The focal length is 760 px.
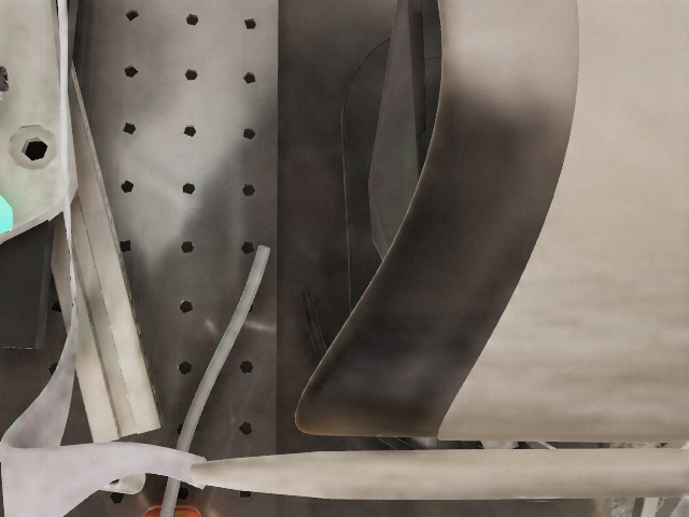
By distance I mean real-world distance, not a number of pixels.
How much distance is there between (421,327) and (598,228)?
0.04m

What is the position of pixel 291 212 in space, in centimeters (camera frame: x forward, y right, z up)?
(34.2, -2.4, 2.1)

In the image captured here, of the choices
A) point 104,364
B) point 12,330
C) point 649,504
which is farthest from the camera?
point 649,504

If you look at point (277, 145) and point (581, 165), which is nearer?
point (581, 165)

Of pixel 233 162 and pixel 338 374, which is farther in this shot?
pixel 233 162

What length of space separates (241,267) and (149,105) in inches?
3.17

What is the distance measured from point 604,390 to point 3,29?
24.2cm

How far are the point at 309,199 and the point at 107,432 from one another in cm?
13.3

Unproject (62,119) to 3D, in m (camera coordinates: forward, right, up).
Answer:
(0.265, -0.099, 0.049)

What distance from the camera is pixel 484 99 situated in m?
0.15

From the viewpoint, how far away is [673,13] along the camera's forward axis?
0.14 meters

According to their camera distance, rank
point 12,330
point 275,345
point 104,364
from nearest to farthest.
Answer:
1. point 12,330
2. point 104,364
3. point 275,345

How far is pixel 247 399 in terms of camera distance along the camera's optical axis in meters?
0.32

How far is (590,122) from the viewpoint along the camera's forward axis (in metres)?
0.14

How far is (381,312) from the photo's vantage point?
150 mm

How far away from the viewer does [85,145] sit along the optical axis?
29.5 centimetres

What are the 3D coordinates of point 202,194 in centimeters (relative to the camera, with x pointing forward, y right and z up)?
(32.4, -6.1, 2.7)

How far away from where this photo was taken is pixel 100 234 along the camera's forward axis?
0.29 meters

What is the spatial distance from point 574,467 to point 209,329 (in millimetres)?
199

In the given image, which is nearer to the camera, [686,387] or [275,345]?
[686,387]

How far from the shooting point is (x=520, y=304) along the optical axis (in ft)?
0.47

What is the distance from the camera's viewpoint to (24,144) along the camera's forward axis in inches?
10.72

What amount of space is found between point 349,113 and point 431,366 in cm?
21.4
